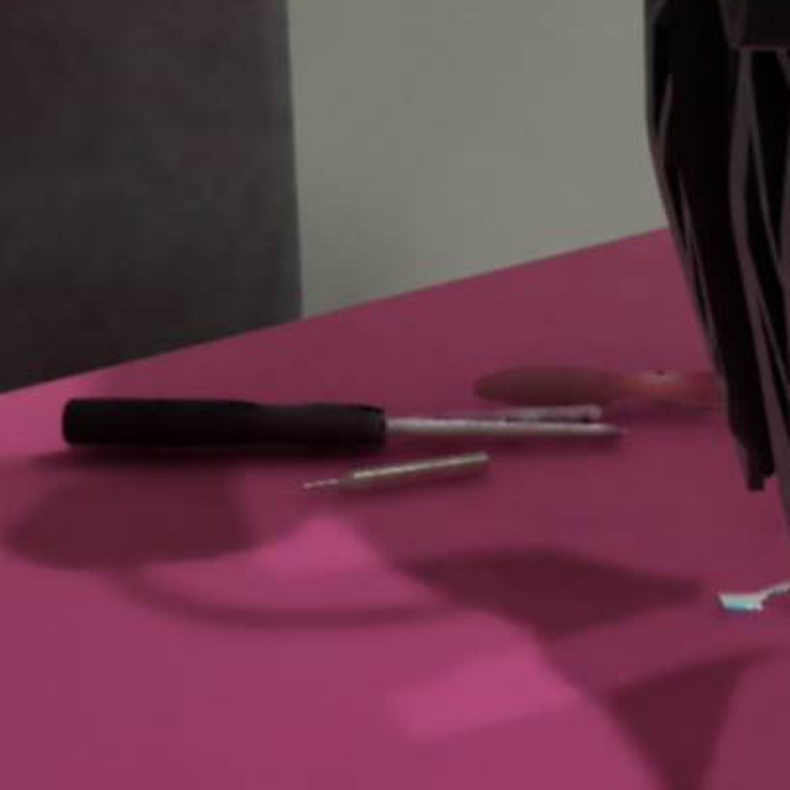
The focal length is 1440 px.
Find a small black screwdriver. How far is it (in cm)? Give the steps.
Position in the image: (166, 425)
Endpoints: (62, 421), (626, 432)
Apparent size = sqrt((626 - 62)^2 + (432 - 421)^2) = 564 px
Physical size: about 8.4 cm
Depth = focal length * physical size / apparent size = 1440 * 8.4 / 564 = 21.4 cm
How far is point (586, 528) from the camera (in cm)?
19.6
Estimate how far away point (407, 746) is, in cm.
14.9
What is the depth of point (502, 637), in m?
0.170
